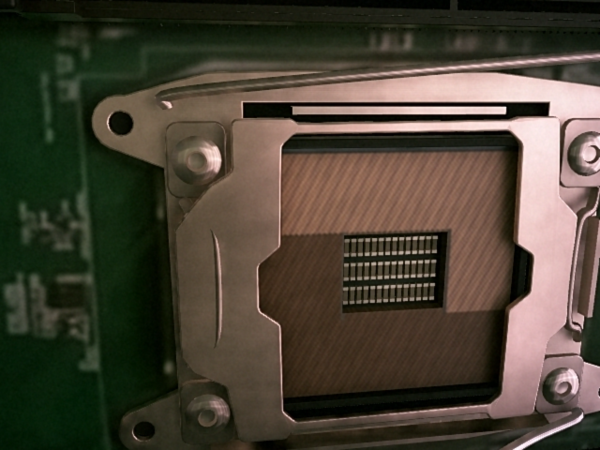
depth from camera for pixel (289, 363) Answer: roughly 0.111 m
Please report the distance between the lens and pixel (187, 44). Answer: roughly 0.098 m
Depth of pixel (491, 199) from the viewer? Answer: roughly 0.109 m
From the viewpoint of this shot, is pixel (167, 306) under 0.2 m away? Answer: yes
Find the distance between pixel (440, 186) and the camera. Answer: roughly 0.107 m
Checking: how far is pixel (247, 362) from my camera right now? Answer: roughly 0.105 m
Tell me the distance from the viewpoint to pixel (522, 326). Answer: roughly 0.113 m
